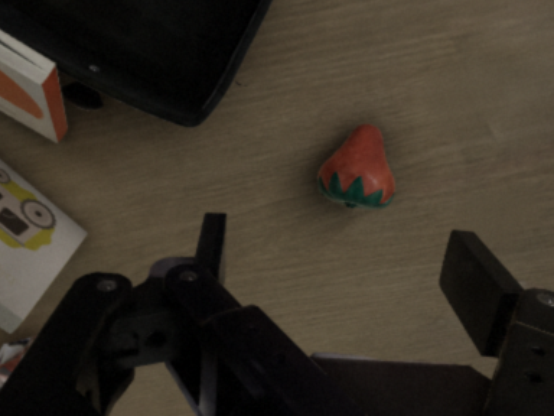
Query: Give me the depth of point (469, 239).
Result: about 159 mm
Query: Q: distance between point (240, 136) and point (406, 123)?
Result: about 103 mm
Query: How far back from the lens is the red strawberry toy seen at (344, 181)?
Result: about 283 mm
Query: Report the depth value at point (309, 45).
Result: about 291 mm
Query: How far does the camera sit from point (406, 123)?
Result: about 312 mm
Query: what depth is point (77, 233) at
Result: about 324 mm
Query: Point (439, 87) is how far from the camera?
Result: about 304 mm
